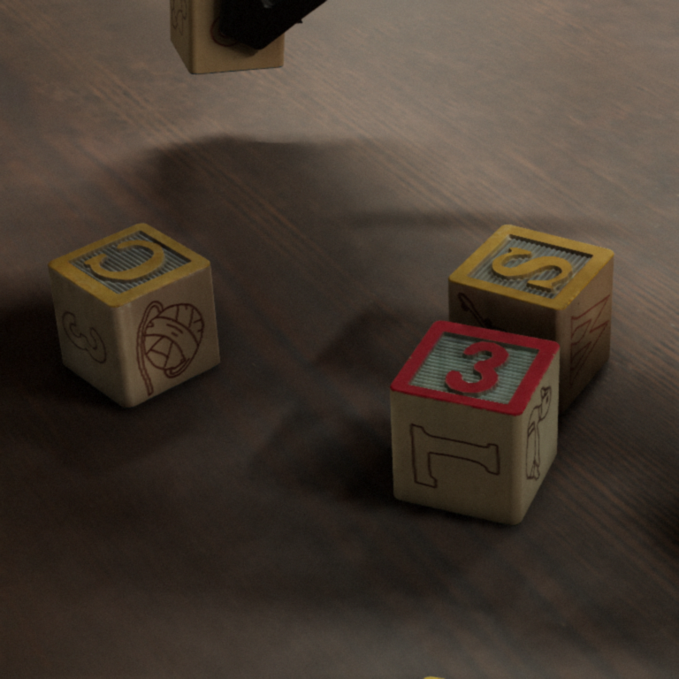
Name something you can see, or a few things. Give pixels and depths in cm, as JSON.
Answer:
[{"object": "number block", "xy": [479, 406], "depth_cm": 36.0}, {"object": "wooden block", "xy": [162, 307], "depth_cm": 41.1}]

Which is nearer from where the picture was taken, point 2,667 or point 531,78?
point 2,667

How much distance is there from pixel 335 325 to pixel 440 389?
0.083 metres

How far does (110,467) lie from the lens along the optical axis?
400 millimetres

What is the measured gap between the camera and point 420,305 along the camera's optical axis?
45.2 centimetres

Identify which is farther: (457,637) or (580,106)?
(580,106)

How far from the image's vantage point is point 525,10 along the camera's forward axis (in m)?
0.615

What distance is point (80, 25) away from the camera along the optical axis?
24.56 inches

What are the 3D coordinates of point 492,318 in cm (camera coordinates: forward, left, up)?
(40.2, -3.6, 0.5)

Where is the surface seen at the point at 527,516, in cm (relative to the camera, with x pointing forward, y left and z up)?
(37.7, -4.1, -3.9)

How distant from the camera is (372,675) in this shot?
0.338m

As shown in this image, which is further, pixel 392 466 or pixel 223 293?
pixel 223 293

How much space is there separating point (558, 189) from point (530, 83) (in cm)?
7.4

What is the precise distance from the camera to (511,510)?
37.1 centimetres

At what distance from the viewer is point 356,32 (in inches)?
23.85

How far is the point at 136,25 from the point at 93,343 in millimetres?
235

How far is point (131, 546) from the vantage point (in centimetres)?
37.5

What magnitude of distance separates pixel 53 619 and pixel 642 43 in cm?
32.2
